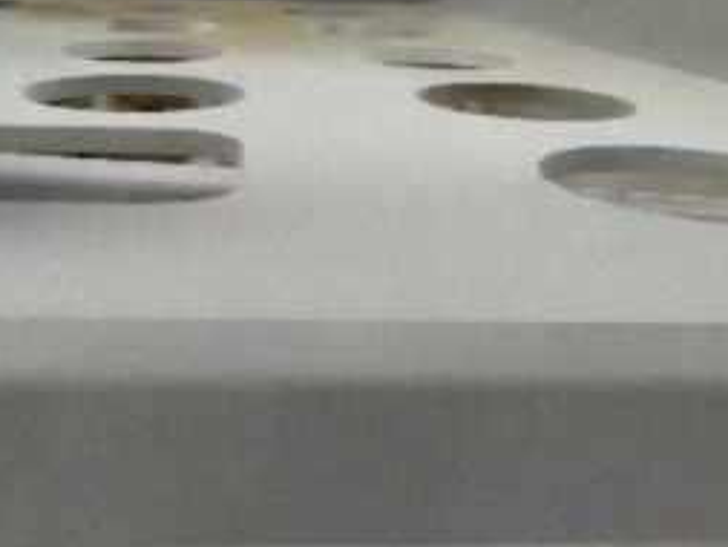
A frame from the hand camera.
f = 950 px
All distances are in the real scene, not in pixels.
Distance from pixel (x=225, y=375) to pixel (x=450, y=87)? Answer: Around 0.051 m.
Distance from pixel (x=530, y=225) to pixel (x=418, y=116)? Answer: Around 0.023 m.
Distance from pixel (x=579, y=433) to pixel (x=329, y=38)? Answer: Around 0.076 m.
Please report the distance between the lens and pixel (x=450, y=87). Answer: Around 0.073 m.
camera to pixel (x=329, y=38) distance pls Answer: Around 0.097 m.
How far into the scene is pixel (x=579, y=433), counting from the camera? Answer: Around 0.027 m.
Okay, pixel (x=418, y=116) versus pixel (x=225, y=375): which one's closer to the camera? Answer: Pixel (x=225, y=375).
